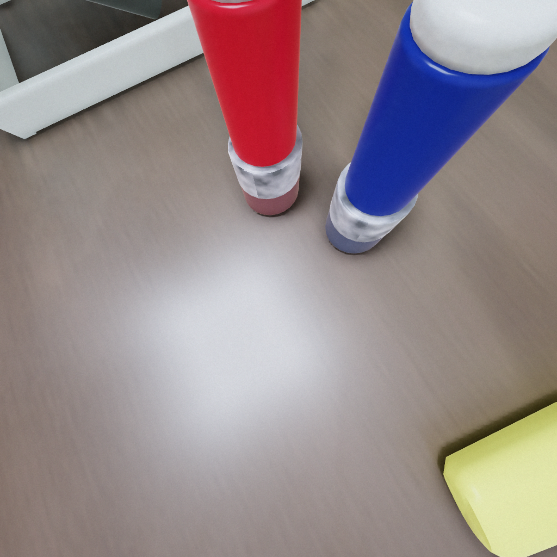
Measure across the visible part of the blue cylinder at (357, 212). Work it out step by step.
True size ≈ 1.9 cm
Opposite edges: (331, 200), (392, 228)
Size in the image = sqrt((392 - 331)^2 + (228 - 200)^2) = 67 px
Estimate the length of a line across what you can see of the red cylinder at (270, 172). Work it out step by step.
True size ≈ 2.1 cm
Opposite edges: (237, 178), (300, 167)
Size in the image = sqrt((300 - 237)^2 + (178 - 167)^2) = 64 px
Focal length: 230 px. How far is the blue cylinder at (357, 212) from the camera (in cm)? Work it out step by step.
Distance = focal length * true size / size in the image = 230 * 1.9 / 67 = 6.5 cm
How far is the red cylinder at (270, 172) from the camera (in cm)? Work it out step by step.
Distance = focal length * true size / size in the image = 230 * 2.1 / 64 = 7.5 cm
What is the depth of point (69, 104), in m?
0.104
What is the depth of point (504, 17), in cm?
2.3
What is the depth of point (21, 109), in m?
0.098
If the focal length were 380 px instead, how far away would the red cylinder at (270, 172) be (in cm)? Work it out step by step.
Distance = focal length * true size / size in the image = 380 * 2.1 / 64 = 12.5 cm
